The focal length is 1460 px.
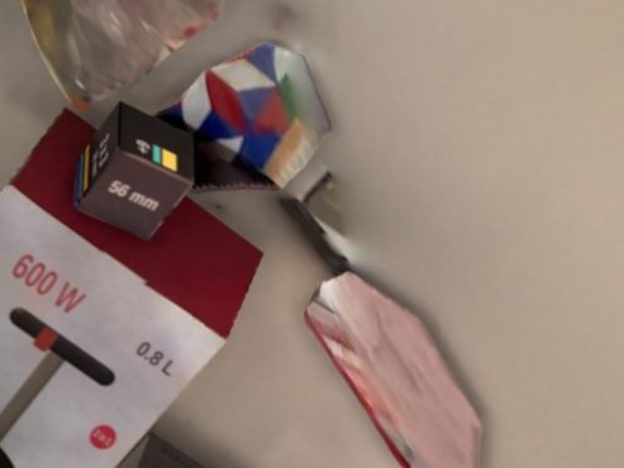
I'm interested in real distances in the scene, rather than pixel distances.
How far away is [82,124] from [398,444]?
0.37 meters

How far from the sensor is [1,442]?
44.45 inches

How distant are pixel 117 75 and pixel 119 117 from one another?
4.9 centimetres

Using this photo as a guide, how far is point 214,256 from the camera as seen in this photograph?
3.601 feet

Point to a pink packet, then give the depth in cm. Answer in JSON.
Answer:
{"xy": [393, 343], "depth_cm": 115.3}

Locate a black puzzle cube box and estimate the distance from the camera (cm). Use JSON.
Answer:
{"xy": [142, 152], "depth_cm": 101.4}

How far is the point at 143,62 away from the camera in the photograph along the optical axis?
1.05 m

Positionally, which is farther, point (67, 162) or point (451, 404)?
point (451, 404)

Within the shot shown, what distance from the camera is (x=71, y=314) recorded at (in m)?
1.06

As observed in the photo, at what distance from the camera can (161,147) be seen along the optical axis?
103.2 centimetres

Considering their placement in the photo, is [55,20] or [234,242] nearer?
[55,20]

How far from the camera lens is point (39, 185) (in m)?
1.03

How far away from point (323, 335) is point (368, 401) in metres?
0.07

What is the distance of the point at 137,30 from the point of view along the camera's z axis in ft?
3.42

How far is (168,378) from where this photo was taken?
1070 millimetres

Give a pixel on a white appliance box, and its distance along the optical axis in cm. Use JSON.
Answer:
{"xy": [87, 343], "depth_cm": 106.7}

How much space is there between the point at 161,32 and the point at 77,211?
141 millimetres

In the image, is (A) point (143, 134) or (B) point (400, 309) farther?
(B) point (400, 309)

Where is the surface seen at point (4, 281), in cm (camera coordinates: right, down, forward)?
(-22.2, 3.4, 105.2)

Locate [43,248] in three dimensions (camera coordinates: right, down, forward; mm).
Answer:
(-190, 10, 1032)
